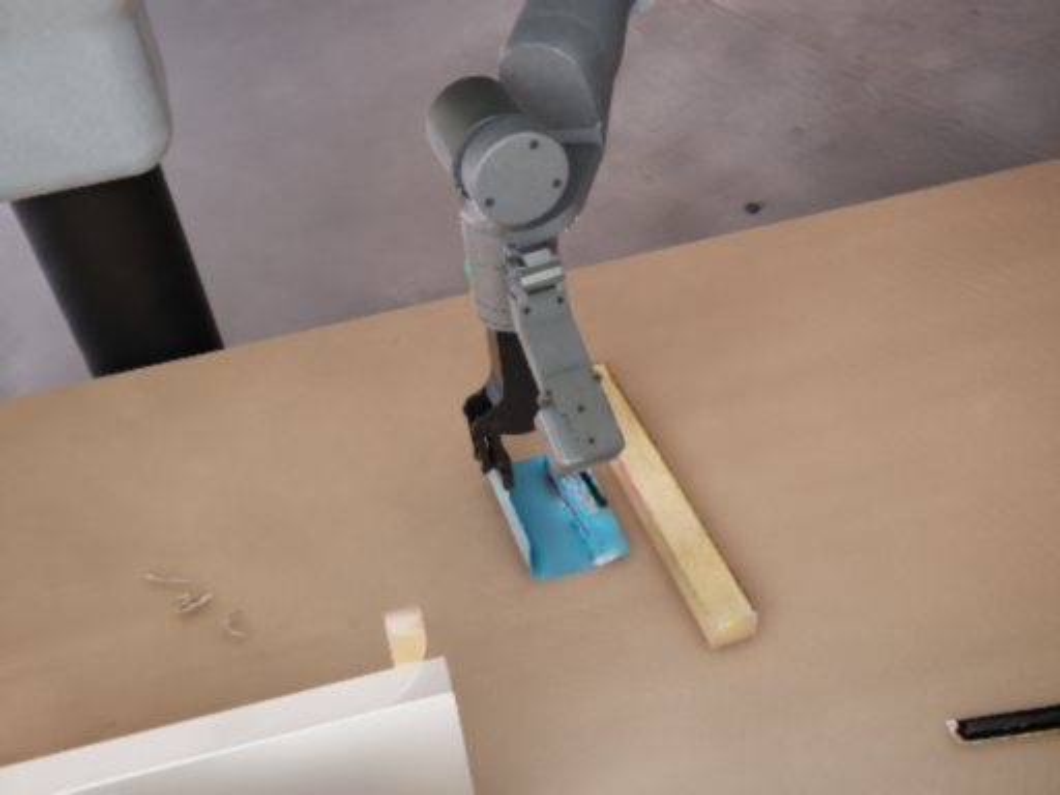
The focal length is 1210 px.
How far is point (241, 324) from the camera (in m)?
2.23
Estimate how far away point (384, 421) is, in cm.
100.8
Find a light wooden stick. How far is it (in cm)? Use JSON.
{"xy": [704, 580], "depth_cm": 85.5}
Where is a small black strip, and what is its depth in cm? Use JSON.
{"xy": [965, 729], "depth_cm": 79.8}
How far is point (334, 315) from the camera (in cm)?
223.4
